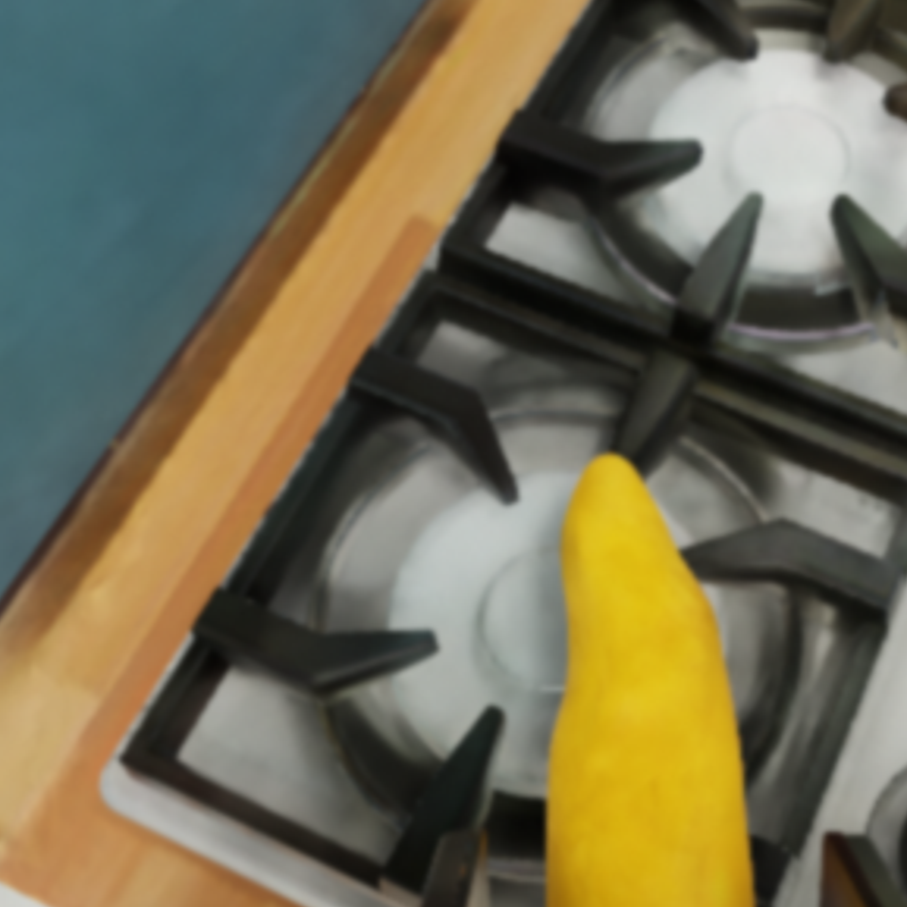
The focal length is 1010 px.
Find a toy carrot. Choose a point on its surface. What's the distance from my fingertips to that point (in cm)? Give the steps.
Where the fingertips would meet: pixel (653, 887), depth: about 16.6 cm
Toy carrot: pixel (641, 896), depth: about 15.6 cm
Forward = object depth - fingertip depth = 15.6 - 16.6 = -1.0 cm
Right of the fingertips: about -0.2 cm
Down from the fingertips: about -0.1 cm
Distance = sqrt(forward^2 + right^2 + down^2) = sqrt((-1.0)^2 + (-0.2)^2 + (-0.1)^2) = 1.0 cm
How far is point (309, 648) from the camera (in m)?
0.205
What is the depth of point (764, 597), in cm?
23.1
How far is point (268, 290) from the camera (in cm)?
27.4
